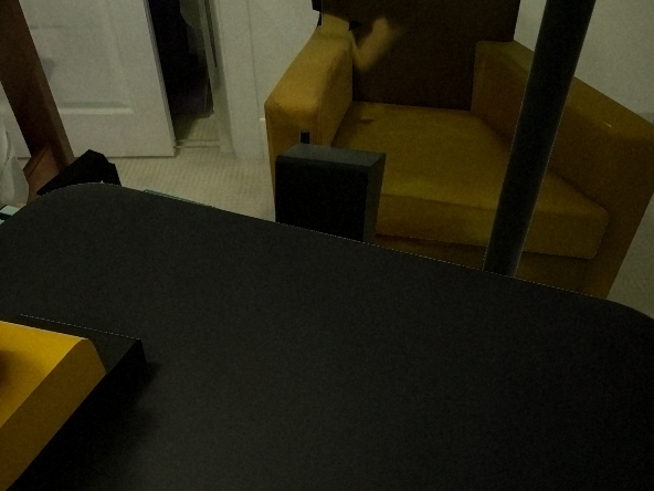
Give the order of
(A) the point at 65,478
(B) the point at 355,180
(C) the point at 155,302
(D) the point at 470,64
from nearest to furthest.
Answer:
(A) the point at 65,478
(C) the point at 155,302
(B) the point at 355,180
(D) the point at 470,64

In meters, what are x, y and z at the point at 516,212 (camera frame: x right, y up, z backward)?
(0.175, 0.030, -0.536)

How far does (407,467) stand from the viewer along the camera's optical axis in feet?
0.84

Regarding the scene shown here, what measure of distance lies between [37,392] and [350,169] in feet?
0.88

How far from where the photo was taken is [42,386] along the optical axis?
0.23 meters

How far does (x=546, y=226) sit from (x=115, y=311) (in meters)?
1.14

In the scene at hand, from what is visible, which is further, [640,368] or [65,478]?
[640,368]

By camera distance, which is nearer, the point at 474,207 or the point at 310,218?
the point at 310,218

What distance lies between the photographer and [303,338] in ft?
1.02

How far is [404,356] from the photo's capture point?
302 millimetres

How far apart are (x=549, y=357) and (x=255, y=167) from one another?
195.2 centimetres

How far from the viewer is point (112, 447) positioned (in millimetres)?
265

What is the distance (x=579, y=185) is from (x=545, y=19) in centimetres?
95.0

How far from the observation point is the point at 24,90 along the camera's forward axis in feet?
3.84

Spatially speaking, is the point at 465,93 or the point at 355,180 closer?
the point at 355,180

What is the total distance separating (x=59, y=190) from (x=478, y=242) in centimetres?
108.2

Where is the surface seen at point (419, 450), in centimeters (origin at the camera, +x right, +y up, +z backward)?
(4.2, -9.2, -26.1)

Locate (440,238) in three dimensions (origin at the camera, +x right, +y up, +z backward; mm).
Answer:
(267, 17, -1367)

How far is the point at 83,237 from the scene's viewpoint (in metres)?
0.38

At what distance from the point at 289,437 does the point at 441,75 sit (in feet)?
4.68

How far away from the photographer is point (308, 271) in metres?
0.35

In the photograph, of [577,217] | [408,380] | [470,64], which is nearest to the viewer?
[408,380]

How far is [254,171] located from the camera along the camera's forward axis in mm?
2159
